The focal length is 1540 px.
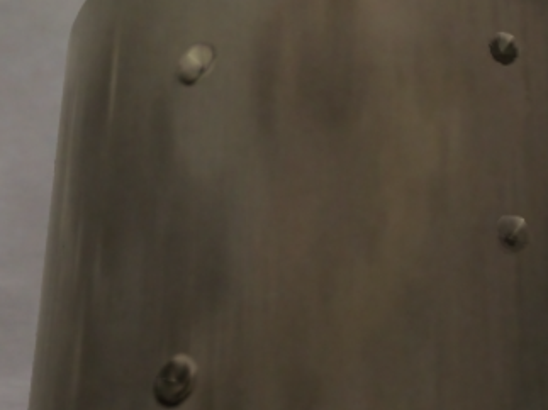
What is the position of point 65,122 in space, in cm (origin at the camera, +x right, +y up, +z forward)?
(-1.7, 0.7, 13.0)

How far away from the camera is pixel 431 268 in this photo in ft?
0.341

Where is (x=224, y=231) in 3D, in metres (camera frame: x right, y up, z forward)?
(-0.003, -0.002, 0.108)

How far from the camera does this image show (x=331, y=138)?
109 millimetres

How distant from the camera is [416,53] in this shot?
0.111 m

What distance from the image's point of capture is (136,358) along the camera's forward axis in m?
0.108

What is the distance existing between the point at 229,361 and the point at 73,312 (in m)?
0.017

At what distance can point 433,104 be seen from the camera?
0.109 metres

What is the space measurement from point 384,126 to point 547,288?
0.64 inches

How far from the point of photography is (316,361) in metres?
0.101

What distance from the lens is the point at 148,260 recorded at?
0.111 meters

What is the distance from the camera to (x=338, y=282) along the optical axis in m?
0.104

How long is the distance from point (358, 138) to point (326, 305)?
13mm

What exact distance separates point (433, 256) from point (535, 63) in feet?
0.061

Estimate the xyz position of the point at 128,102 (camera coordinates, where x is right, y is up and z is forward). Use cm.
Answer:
(-1.1, 0.8, 11.9)

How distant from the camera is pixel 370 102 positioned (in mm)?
110
